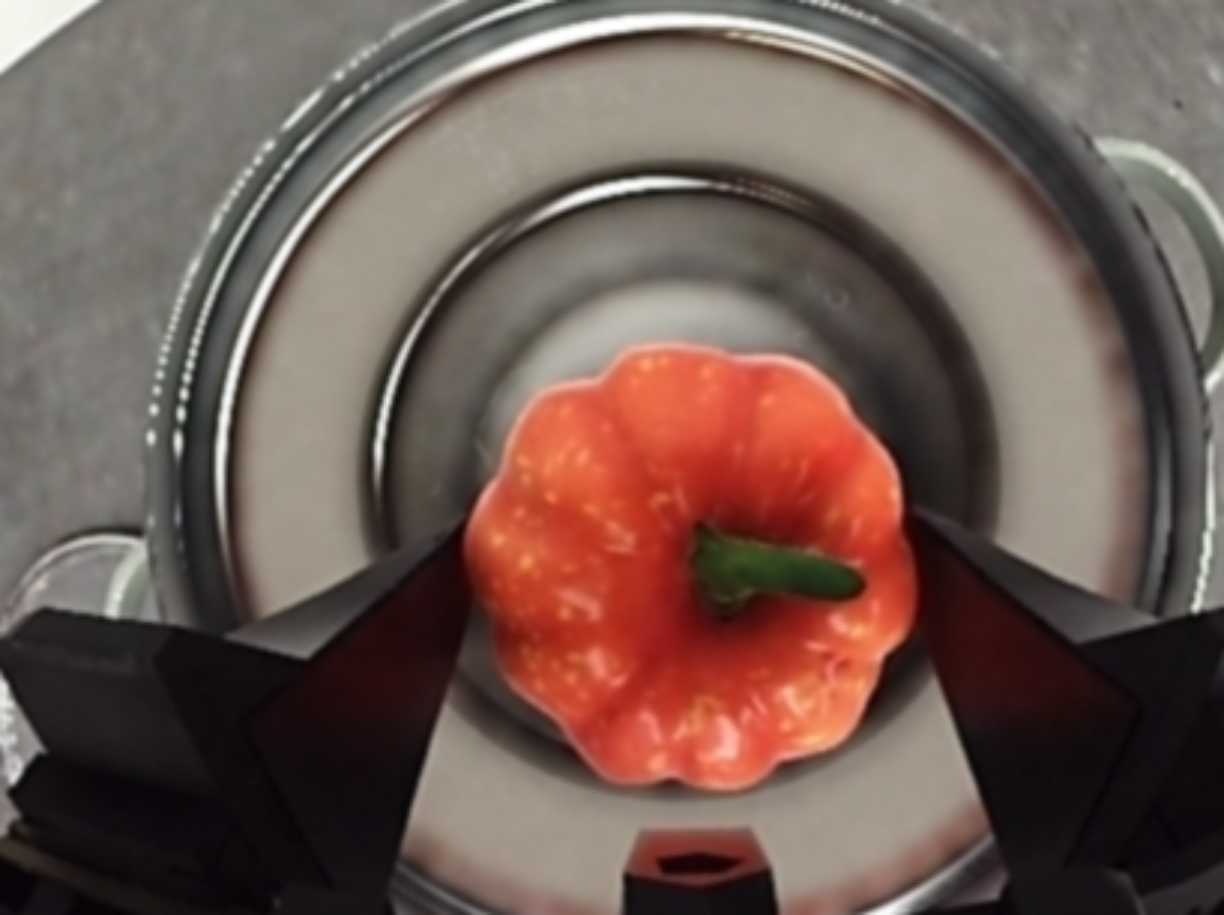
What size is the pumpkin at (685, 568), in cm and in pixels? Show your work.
Actual size ~ 7.0 cm
Endpoints: (497, 663), (894, 465)
Size in the image = sqrt((894 - 497)**2 + (663 - 465)**2) = 444 px
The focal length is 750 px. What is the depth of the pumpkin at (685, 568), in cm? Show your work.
Depth = focal length * actual size / size in the image = 750 * 7.0 / 444 = 11.8 cm
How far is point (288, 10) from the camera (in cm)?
29.3
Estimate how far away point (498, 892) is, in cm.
13.7
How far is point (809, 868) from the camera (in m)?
0.152
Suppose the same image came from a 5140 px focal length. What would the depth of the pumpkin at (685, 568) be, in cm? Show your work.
Depth = focal length * actual size / size in the image = 5140 * 7.0 / 444 = 81.0 cm
